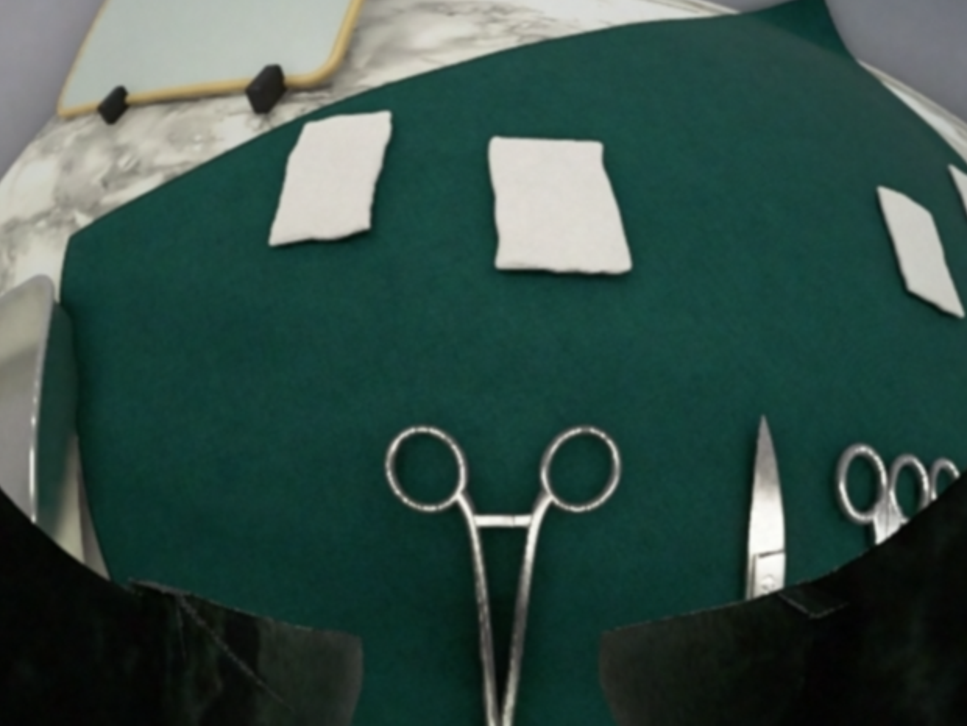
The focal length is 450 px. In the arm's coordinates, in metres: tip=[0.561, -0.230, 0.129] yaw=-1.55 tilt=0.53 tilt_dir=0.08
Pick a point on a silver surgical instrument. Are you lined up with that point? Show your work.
Silver surgical instrument: pixel (889, 522)
Spot straight below the gripper: (483, 608)
Error right in the image ≈ 0.144 m
Error up in the image ≈ 0.002 m
Image right, in the arm's axes = (cos(yaw), sin(yaw)) = (cos(-1.55), sin(-1.55)) = (0.021, -1.000)
Image up, in the arm's axes = (-sin(yaw), cos(yaw)) = (1.000, 0.021)
Move = error right · image right + error up · image up = 0.144 · (0.021, -1.000) + 0.002 · (1.000, 0.021) = (0.005, -0.144) m
New position = tip + move = (0.561, -0.230) + (0.005, -0.144) = (0.566, -0.374) m
Length of the move = √(0.005² + (-0.144)²) = 0.144 m
Lined up (within 0.02 m)? 0.144 ≥ 0.02, so no
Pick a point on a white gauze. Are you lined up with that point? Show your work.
White gauze: pixel (573, 200)
Spot straight below the gripper: (483, 608)
Error right in the image ≈ 0.037 m
Error up in the image ≈ 0.138 m
Image right, in the arm's axes = (cos(yaw), sin(yaw)) = (cos(-1.55), sin(-1.55)) = (0.021, -1.000)
Image up, in the arm's axes = (-sin(yaw), cos(yaw)) = (1.000, 0.021)
Move = error right · image right + error up · image up = 0.037 · (0.021, -1.000) + 0.138 · (1.000, 0.021) = (0.139, -0.034) m
New position = tip + move = (0.561, -0.230) + (0.139, -0.034) = (0.700, -0.264) m
Length of the move = √(0.139² + (-0.034)²) = 0.143 m
Lined up (within 0.02 m)? 0.143 ≥ 0.02, so no
